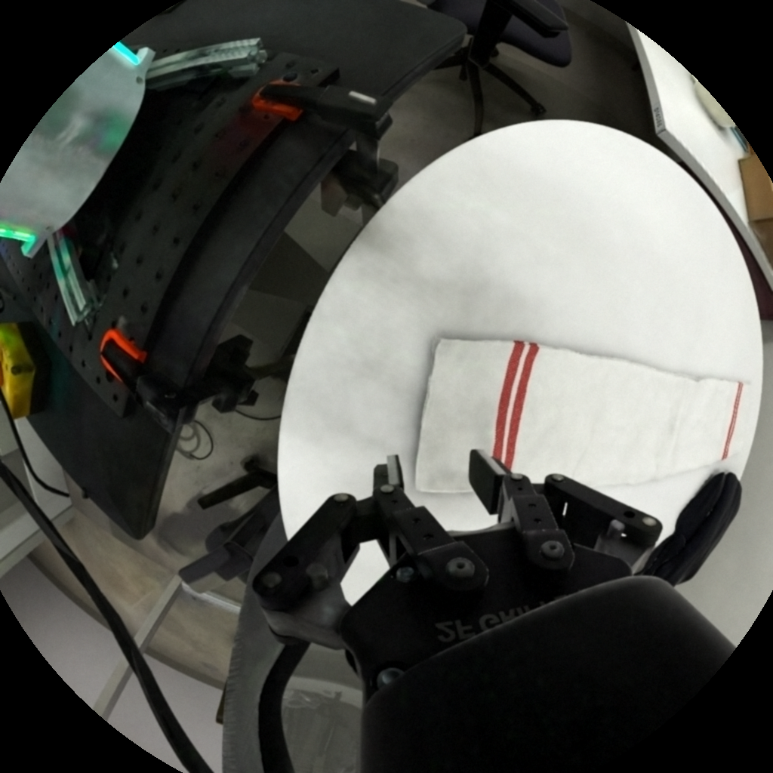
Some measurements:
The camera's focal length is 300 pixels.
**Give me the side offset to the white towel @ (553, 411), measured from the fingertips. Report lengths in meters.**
Should be 0.128 meters to the right.

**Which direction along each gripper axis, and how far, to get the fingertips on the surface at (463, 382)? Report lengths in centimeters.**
It's 3.8 centimeters to the right, 3.5 centimeters up and 7.8 centimeters forward.

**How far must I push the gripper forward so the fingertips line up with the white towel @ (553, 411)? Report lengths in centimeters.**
Around 7.7 centimeters to go.

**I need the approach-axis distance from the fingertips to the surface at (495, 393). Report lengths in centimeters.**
Around 7.9 centimeters forward.

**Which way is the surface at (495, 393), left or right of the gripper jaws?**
I'd say right.

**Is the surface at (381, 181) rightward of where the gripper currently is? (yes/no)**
No.

